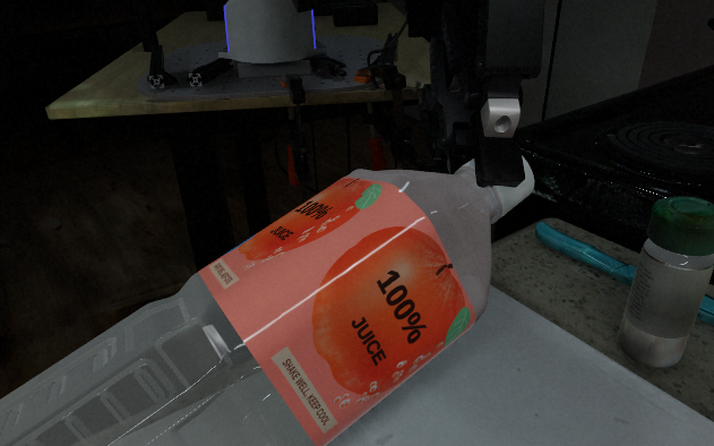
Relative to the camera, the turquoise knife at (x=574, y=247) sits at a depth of 0.478 m.
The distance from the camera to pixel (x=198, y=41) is 1.259 m.
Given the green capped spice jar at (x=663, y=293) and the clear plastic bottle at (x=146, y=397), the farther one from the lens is the green capped spice jar.
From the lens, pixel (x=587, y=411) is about 0.321 m away.
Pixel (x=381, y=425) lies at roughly 0.317 m from the camera.
